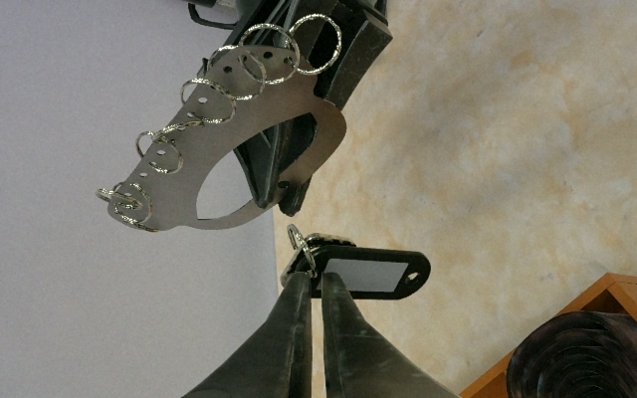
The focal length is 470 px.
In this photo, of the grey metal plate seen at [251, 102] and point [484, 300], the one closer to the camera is the grey metal plate seen at [251, 102].
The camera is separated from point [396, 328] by forty-five centimetres.
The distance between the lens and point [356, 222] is fifty-three centimetres.
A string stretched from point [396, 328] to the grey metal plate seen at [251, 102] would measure thirty-two centimetres.
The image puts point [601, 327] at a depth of twenty-eight centimetres.
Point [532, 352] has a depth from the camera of twenty-seven centimetres.
